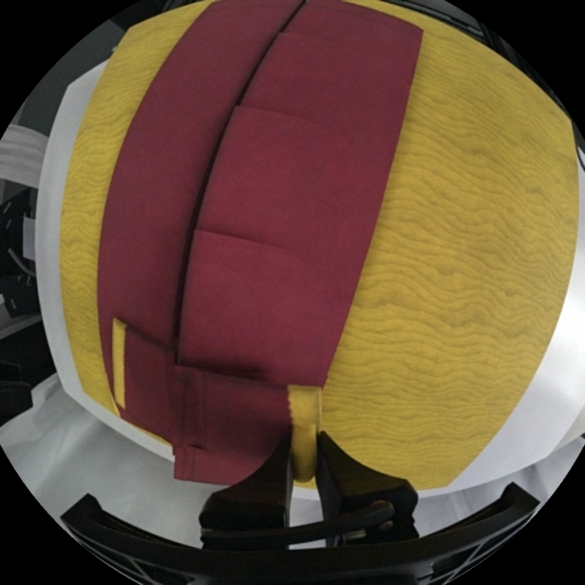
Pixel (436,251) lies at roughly eleven centimetres from the camera.
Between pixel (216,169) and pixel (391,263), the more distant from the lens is pixel (391,263).
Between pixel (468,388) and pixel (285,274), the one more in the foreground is pixel (285,274).
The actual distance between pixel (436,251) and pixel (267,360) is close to eleven centimetres.
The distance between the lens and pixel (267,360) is eleven centimetres.
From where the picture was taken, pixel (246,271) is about ten centimetres away.
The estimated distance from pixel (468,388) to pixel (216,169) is twenty-two centimetres.
